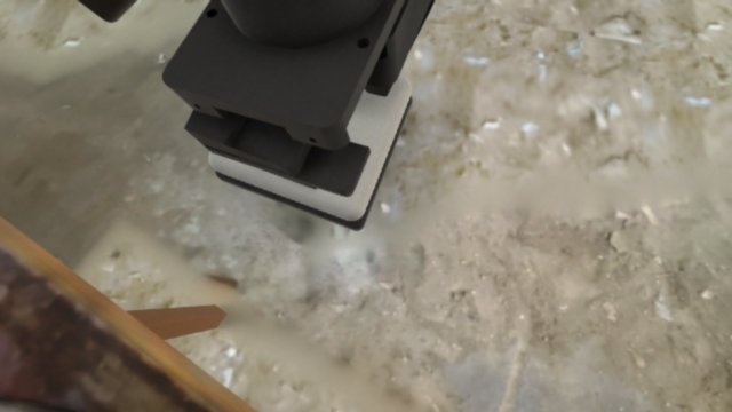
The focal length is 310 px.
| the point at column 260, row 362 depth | 91 cm |
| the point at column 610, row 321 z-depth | 94 cm |
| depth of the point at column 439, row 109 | 113 cm |
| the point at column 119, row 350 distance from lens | 23 cm |
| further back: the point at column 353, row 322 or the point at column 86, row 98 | The point at column 86, row 98 |
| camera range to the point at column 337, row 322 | 94 cm |
